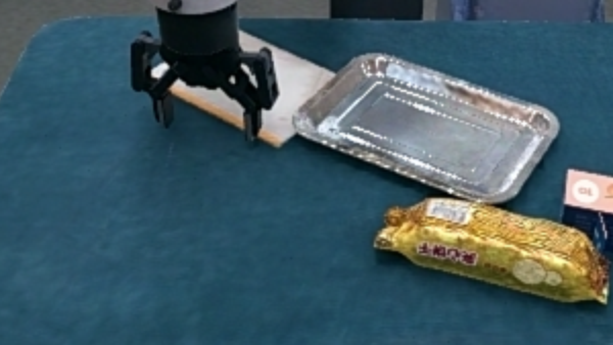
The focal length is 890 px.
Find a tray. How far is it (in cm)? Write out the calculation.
Position in the image: (436, 139)
Edge pixels: (316, 90), (536, 164)
Size in pixels = sqrt((536 - 316)^2 + (164 - 90)^2) = 232 px
Actual size: about 25.7 cm
Distance = focal length * actual size / size in pixels = 890 * 25.7 / 232 = 98.6 cm
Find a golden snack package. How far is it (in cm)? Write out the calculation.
Position in the image: (493, 235)
Edge pixels: (384, 218), (608, 274)
Size in pixels = sqrt((608 - 384)^2 + (274 - 218)^2) = 231 px
Actual size: about 20.6 cm
Distance = focal length * actual size / size in pixels = 890 * 20.6 / 231 = 79.4 cm
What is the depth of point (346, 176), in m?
0.899
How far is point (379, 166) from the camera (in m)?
0.914
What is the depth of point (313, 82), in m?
1.026
